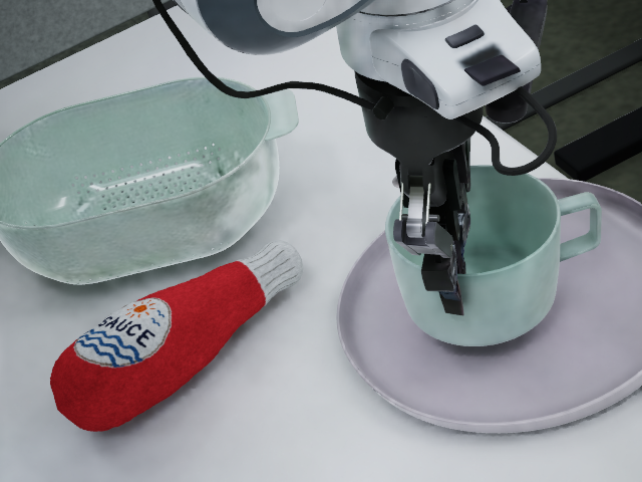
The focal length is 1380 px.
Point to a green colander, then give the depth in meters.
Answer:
(178,106), 1.266 meters

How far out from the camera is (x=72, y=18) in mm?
1520

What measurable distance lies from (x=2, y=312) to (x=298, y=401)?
0.313 meters

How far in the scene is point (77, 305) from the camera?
1196mm

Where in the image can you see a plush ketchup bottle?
[103, 373]

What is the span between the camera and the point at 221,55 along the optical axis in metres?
1.458

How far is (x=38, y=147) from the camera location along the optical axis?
4.147 ft

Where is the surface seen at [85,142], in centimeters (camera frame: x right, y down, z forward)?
(-21.8, -9.2, 127.8)

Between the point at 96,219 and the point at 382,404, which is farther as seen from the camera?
the point at 96,219

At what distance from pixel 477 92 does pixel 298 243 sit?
460mm

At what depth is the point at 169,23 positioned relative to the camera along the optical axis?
846 mm

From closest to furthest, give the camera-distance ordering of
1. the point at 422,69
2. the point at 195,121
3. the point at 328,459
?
the point at 422,69, the point at 328,459, the point at 195,121

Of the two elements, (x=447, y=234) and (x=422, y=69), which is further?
(x=447, y=234)

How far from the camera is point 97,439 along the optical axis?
1.067m

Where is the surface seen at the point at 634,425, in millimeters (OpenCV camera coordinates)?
(219, 129, 963)

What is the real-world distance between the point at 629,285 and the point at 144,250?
39.7 centimetres

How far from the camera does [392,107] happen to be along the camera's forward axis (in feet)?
2.654

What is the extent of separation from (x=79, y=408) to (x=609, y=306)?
1.331 ft

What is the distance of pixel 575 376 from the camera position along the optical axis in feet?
3.292
